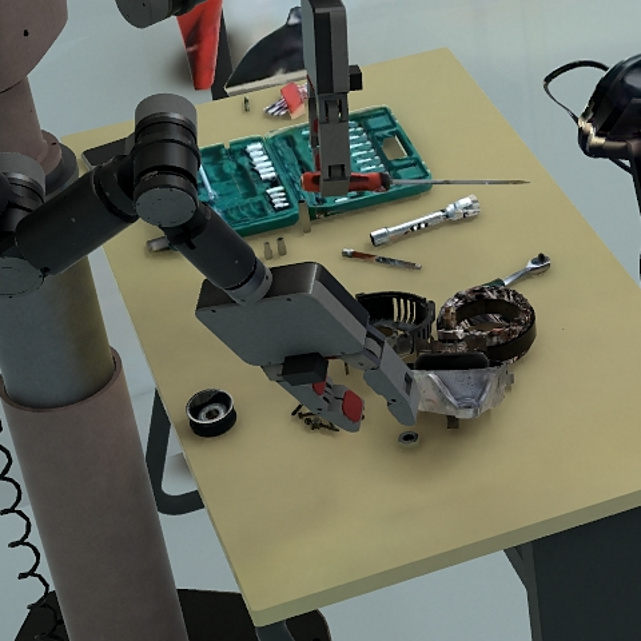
Hey, how wide's the black pulley, in metres?
0.06 metres

How far from the camera would you say the black pulley is, in metres?
2.53 metres

